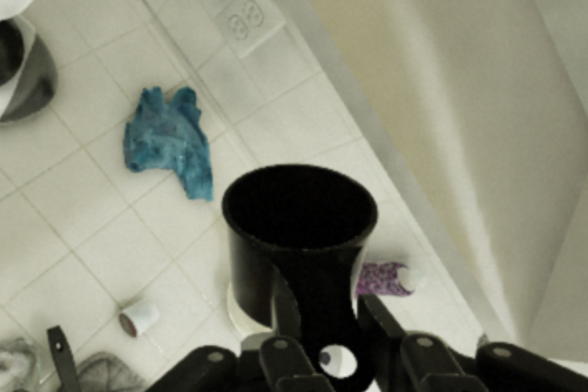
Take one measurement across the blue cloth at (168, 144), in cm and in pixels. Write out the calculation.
Real span: about 14.1 cm
Edges: (122, 144), (208, 144)
Span in the image = 208 - 122 = 86 px
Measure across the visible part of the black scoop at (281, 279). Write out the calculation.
Real span: about 6.4 cm
Edges: (230, 278), (356, 281)
Span in the image = sqrt((356 - 230)^2 + (281 - 278)^2) = 126 px
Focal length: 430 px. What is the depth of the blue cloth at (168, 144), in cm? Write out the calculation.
Distance = focal length * real span / span in the image = 430 * 14.1 / 86 = 70.5 cm
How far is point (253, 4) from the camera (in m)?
0.584
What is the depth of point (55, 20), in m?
0.649
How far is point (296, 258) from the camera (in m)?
0.181
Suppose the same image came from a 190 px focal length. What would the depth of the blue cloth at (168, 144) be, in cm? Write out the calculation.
Distance = focal length * real span / span in the image = 190 * 14.1 / 86 = 31.2 cm
